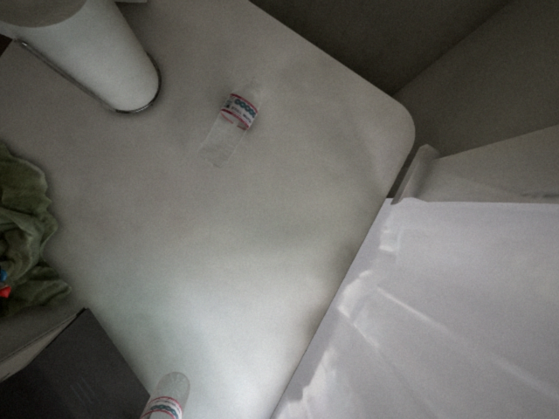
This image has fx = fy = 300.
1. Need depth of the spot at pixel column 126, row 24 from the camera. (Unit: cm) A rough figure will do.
44 cm
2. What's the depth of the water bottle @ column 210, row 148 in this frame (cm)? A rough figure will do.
58 cm
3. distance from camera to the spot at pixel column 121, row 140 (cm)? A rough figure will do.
61 cm
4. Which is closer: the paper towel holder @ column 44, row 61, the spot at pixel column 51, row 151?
the paper towel holder @ column 44, row 61
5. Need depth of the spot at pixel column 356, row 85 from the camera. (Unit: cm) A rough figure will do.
67 cm
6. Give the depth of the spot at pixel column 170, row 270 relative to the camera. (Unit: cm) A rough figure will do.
61 cm
